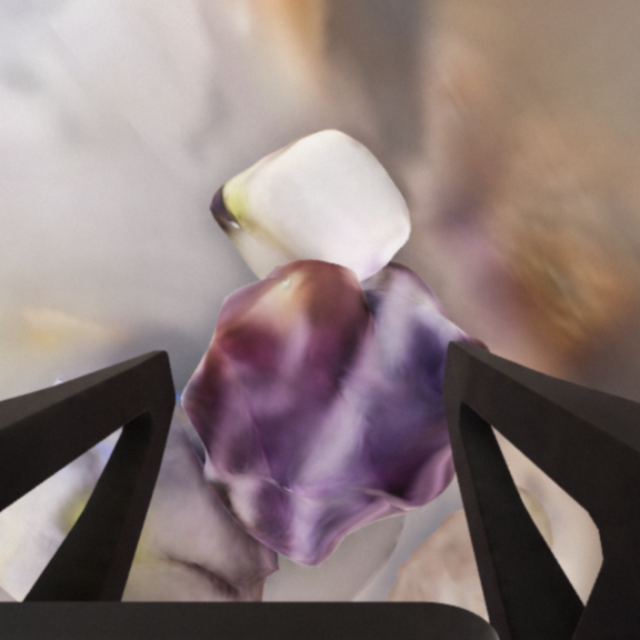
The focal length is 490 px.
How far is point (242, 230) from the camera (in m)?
0.136
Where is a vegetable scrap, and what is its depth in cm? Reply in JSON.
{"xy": [361, 217], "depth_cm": 12.2}
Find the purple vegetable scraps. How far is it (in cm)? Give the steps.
Position in the image: (303, 381)
Opposite edges: (203, 473), (453, 324)
Size in the image = √((453 - 203)² + (473 - 324)²) = 291 px
True size ≈ 7.7 cm
Depth = focal length · true size / size in the image = 490 · 7.7 / 291 = 13.0 cm
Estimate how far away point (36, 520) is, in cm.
12.7
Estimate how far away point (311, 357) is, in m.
0.122
